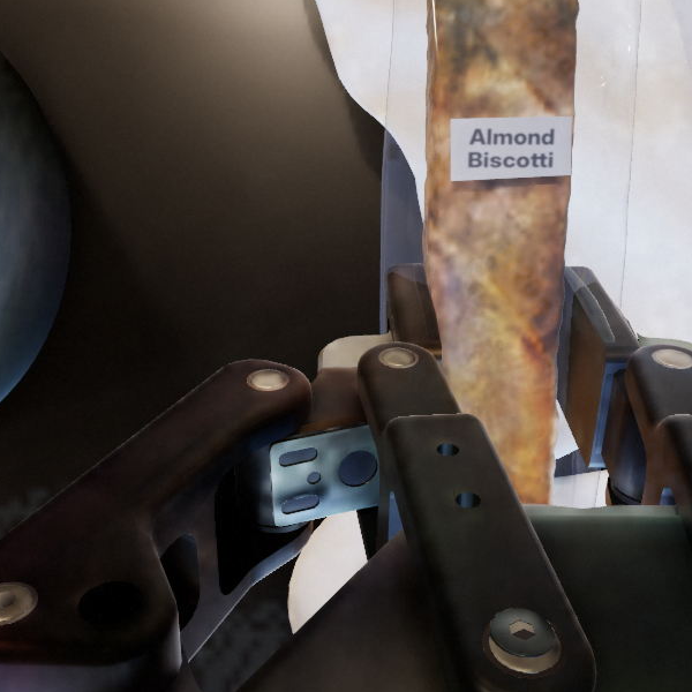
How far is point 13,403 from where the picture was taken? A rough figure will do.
About 31 cm.
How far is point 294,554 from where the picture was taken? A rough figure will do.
About 13 cm.
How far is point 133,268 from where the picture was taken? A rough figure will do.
About 30 cm.
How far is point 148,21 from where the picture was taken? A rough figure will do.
About 29 cm.
